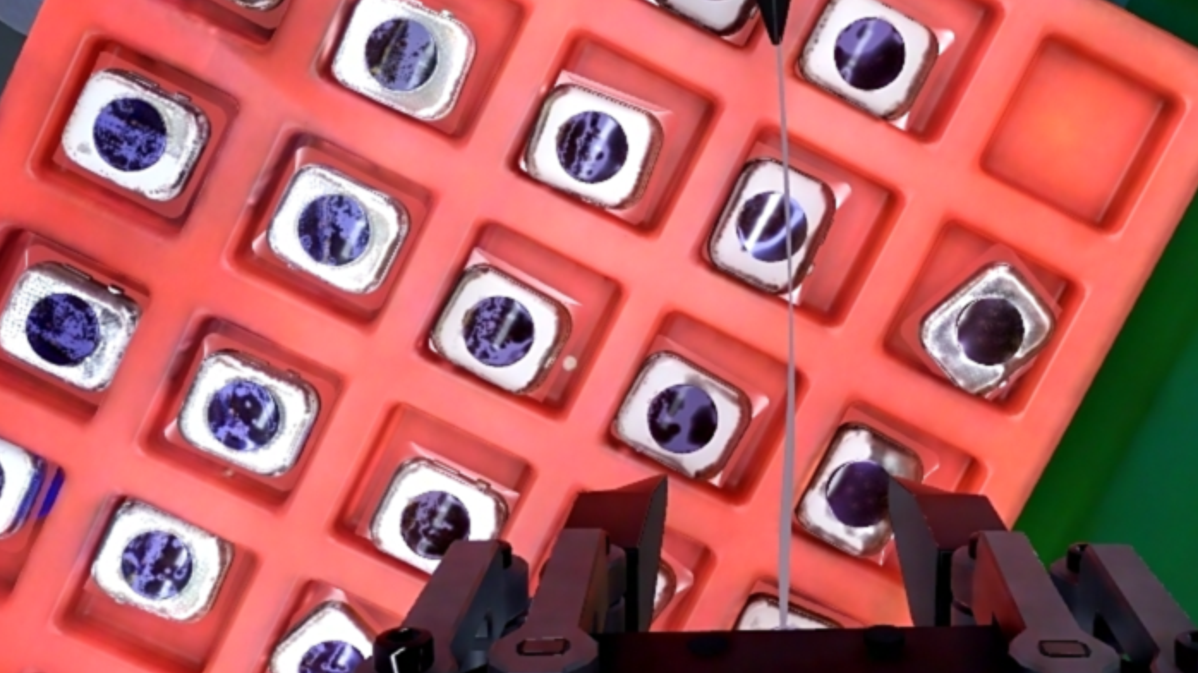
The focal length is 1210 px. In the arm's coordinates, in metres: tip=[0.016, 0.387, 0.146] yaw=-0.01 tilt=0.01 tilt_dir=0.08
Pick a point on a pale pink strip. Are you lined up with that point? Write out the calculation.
Pale pink strip: pixel (786, 495)
Spot straight below the gripper: (761, 316)
Offset right in the picture ≈ 0.004 m
Offset up in the picture ≈ -0.021 m
Picture right, in the arm's axes = (cos(yaw), sin(yaw)) = (cos(-0.01), sin(-0.01)) = (1.000, -0.010)
Picture up, in the arm's axes = (-sin(yaw), cos(yaw)) = (0.010, 1.000)
Move = offset right * picture right + offset up * picture up = 0.004 * (1.000, -0.010) + (-0.021) * (0.010, 1.000) = (0.004, -0.021) m
Target = tip + move = (0.016, 0.387) + (0.004, -0.021) = (0.020, 0.366) m
Distance to move = sqrt(0.004^2 + (-0.021)^2) = 0.021 m
Lined up (within 0.02 m)? 0.021 >= 0.02, so no
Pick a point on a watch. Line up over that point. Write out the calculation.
Watch: pixel (239, 385)
Spot straight below the gripper: (761, 316)
Offset right in the picture ≈ -0.189 m
Offset up in the picture ≈ -0.028 m
Picture right, in the arm's axes = (cos(yaw), sin(yaw)) = (cos(-0.01), sin(-0.01)) = (1.000, -0.010)
Picture up, in the arm's axes = (-sin(yaw), cos(yaw)) = (0.010, 1.000)
Move = offset right * picture right + offset up * picture up = -0.189 * (1.000, -0.010) + (-0.028) * (0.010, 1.000) = (-0.189, -0.026) m
Target = tip + move = (0.016, 0.387) + (-0.189, -0.026) = (-0.173, 0.361) m
Distance to move = sqrt((-0.189)^2 + (-0.026)^2) = 0.191 m
Lined up to begin with (within 0.02 m)? 0.191 >= 0.02, so no
